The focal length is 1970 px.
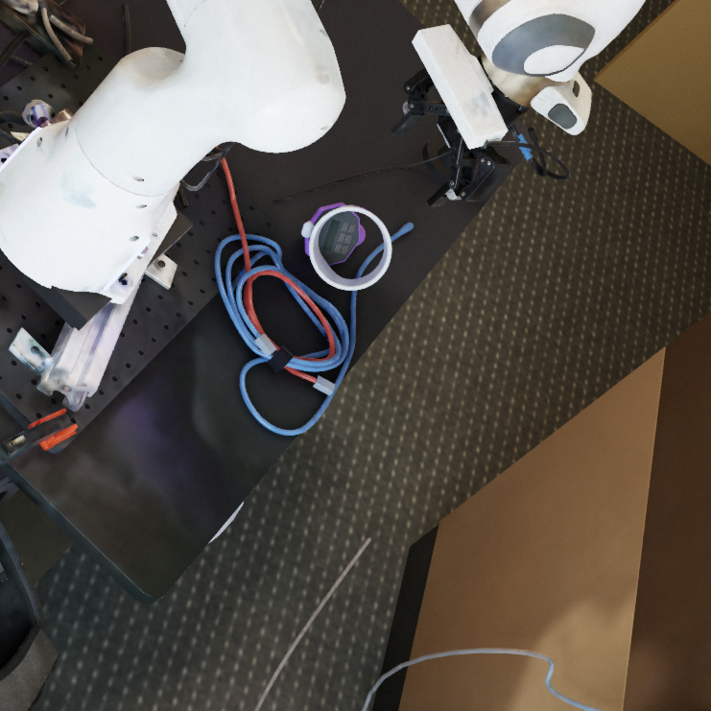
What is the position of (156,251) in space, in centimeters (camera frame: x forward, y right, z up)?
(192.3, -19.4, 10.1)

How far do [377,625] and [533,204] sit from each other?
1094mm

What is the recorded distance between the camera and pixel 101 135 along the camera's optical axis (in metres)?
1.714

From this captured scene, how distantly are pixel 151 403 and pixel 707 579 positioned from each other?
2.280ft

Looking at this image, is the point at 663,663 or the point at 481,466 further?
the point at 481,466

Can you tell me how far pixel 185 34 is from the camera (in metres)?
1.630

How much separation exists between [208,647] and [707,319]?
80.3 centimetres

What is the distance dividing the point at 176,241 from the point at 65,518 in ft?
1.078

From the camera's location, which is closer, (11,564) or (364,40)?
(11,564)

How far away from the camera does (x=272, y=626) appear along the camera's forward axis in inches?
109.27

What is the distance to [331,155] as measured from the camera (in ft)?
7.515

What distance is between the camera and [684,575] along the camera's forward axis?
89.15 inches

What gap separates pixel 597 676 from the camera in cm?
230.5

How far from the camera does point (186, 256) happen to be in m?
2.038

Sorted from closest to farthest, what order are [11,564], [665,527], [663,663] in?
[11,564]
[663,663]
[665,527]

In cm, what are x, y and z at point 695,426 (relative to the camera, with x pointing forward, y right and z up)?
(244.4, 42.0, -8.8)

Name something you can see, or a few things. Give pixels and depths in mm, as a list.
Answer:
- toy [335, 223]: 2156 mm

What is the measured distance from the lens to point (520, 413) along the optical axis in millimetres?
3350
